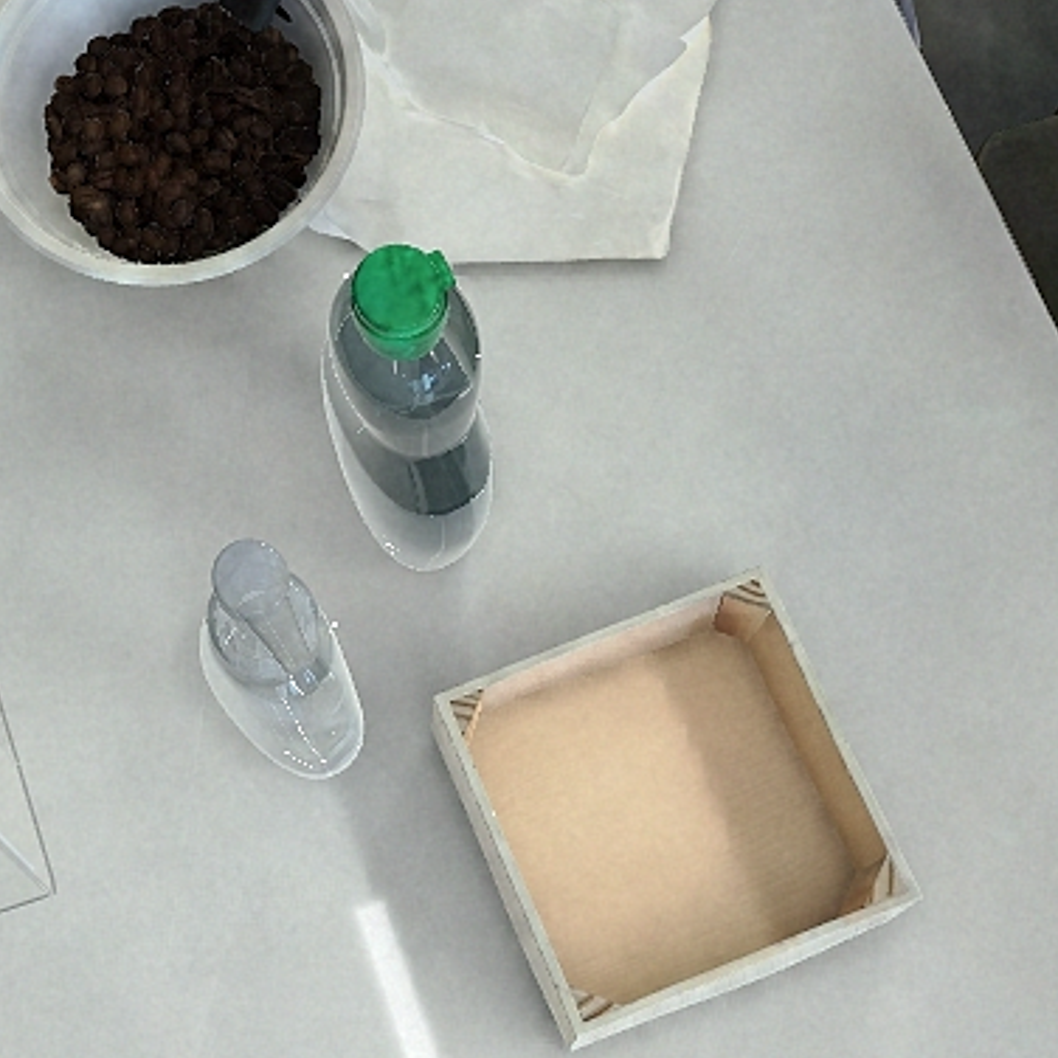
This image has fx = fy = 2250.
Q: What's the actual width of the wooden box at (x=682, y=730)?
[A] 135 millimeters [B] 419 millimeters [C] 238 millimeters [D] 738 millimeters
A: A
Q: Looking at this photo, what's the depth of the dish soap bottle at (x=412, y=431)?
[A] 490 millimeters [B] 746 millimeters
A: B
